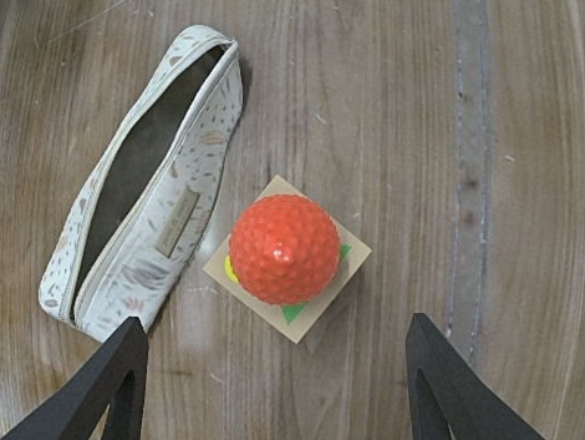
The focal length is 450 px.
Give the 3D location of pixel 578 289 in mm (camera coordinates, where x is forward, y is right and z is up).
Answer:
(285, 211, -46)

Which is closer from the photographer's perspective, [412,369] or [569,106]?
[412,369]

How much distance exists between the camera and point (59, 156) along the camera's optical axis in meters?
0.289

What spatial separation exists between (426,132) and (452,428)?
9.24 inches

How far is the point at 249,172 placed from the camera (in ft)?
0.945

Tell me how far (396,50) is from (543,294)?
198 millimetres

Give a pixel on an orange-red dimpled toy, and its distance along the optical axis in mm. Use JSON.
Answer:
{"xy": [278, 259], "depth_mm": 129}

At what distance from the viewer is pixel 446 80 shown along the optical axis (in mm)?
290

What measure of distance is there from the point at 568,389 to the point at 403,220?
18.6 centimetres

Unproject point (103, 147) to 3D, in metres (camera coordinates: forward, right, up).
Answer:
(0.289, -0.128, 0.051)

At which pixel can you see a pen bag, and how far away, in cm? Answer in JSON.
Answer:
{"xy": [186, 153], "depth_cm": 25.2}

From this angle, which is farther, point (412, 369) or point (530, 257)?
point (530, 257)

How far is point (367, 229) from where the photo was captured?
0.287 metres

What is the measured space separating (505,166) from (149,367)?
27.9 centimetres

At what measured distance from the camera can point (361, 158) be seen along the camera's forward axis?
0.946 feet

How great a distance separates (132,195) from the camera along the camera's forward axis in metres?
0.287

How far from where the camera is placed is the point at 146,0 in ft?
0.961

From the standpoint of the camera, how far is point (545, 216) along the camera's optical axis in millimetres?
287
